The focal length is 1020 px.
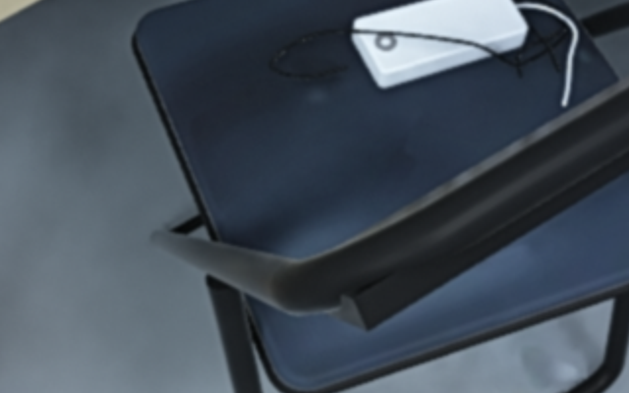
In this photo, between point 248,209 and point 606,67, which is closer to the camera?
point 248,209

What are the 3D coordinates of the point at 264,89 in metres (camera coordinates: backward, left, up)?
(-0.950, 0.047, 0.100)

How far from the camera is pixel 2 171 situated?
138.8 centimetres

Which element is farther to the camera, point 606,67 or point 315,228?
point 606,67

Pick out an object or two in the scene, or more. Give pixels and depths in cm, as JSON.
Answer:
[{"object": "white power bank", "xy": [474, 8], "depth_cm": 96.8}, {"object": "black chair", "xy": [343, 195], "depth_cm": 89.9}]

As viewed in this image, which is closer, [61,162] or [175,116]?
[175,116]

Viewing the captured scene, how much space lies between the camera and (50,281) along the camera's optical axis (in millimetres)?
1313

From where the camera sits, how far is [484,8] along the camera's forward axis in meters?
0.97

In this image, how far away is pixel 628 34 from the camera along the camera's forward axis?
1531 millimetres

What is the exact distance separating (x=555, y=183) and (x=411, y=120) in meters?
0.51

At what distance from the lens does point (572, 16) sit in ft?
3.28

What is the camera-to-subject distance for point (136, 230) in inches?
53.24

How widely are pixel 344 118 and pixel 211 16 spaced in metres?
0.17

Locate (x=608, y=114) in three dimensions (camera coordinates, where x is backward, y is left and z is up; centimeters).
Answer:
(-43.9, -12.3, 3.5)

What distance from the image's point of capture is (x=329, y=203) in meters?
0.90

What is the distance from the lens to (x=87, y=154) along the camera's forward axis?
140.6 centimetres

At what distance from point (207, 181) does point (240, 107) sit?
0.08m
